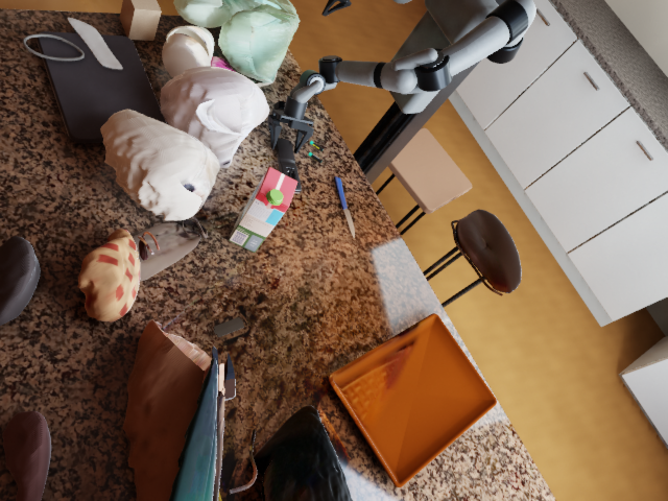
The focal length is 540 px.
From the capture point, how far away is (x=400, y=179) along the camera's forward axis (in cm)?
221.9

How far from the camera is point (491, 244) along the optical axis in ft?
6.990

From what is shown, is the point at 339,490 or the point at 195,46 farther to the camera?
the point at 195,46

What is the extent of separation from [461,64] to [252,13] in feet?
1.813

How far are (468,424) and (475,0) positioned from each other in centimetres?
107.7

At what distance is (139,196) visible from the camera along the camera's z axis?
1130mm

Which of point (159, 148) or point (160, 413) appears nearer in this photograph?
point (160, 413)

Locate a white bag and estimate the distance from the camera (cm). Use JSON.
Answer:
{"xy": [147, 169], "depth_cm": 110.7}

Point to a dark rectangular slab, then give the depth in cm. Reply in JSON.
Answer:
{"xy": [104, 94], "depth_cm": 130.2}

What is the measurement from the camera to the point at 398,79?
131.4 centimetres

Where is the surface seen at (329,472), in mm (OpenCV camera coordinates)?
(-9, 441, 1080)

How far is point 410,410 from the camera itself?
1282 mm

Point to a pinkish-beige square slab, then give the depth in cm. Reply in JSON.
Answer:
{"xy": [415, 164], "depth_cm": 228.4}

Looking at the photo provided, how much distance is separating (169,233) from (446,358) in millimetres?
759

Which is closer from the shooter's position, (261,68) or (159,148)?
(159,148)

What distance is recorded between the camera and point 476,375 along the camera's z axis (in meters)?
1.409

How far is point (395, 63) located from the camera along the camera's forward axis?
1.309 m

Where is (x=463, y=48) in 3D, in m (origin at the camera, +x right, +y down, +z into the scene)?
(0.309, -0.480, 1.291)

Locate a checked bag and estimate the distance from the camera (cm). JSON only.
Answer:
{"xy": [105, 264], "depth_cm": 99.7}

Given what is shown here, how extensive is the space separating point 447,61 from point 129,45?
815 mm

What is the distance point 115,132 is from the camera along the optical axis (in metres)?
1.137
